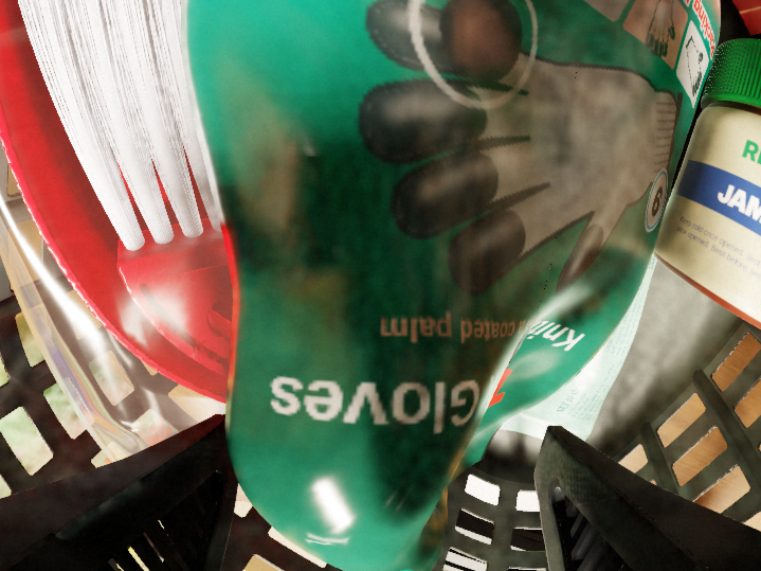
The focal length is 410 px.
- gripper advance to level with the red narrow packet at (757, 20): 0.064 m
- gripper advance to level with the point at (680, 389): 0.058 m
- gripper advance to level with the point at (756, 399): 0.076 m
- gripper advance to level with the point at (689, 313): 0.071 m
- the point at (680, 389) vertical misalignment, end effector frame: Down by 0.029 m
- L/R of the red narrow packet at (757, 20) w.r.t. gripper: Right
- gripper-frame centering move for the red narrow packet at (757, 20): Right by 0.149 m, up by 0.140 m
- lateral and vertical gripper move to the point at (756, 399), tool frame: Right by 0.226 m, down by 0.058 m
